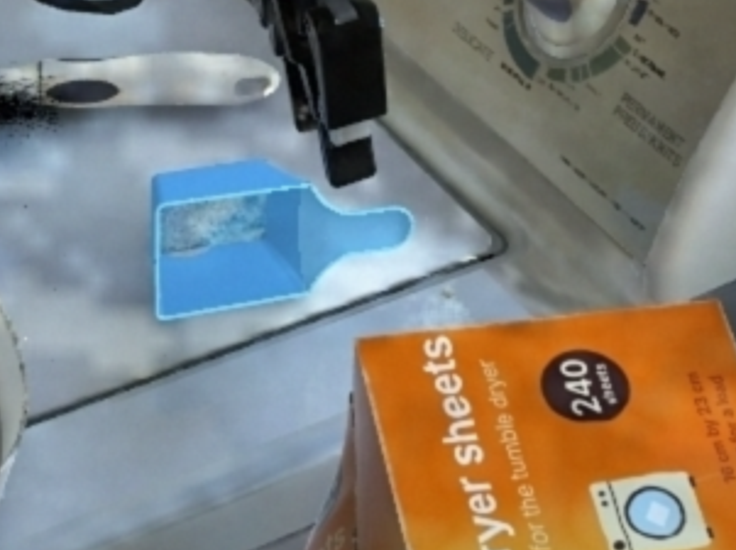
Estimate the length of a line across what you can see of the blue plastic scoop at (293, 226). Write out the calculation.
True size ≈ 12.0 cm
Endpoints: (152, 248), (405, 209)
Size in the image = √((405 − 152)² + (248 − 209)²) = 256 px
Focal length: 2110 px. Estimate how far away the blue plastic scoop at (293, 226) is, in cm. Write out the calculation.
Depth = focal length × true size ÷ size in the image = 2110 × 12.0 ÷ 256 = 98.9 cm
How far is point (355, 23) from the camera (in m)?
0.843
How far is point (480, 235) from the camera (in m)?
1.031
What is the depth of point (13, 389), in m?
0.846
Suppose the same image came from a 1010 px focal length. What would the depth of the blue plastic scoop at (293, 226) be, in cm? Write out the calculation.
Depth = focal length × true size ÷ size in the image = 1010 × 12.0 ÷ 256 = 47.3 cm
